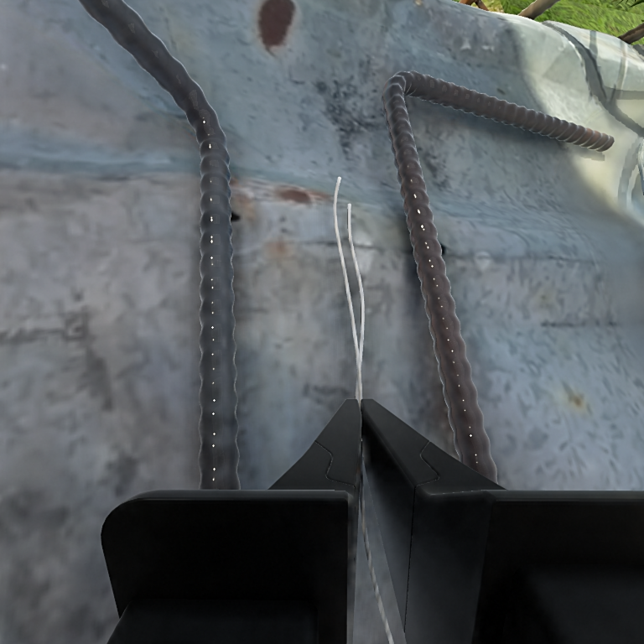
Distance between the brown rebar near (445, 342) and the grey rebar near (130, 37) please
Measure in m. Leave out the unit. 0.148
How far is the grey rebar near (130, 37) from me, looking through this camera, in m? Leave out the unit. 0.103
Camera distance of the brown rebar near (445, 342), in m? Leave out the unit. 0.119
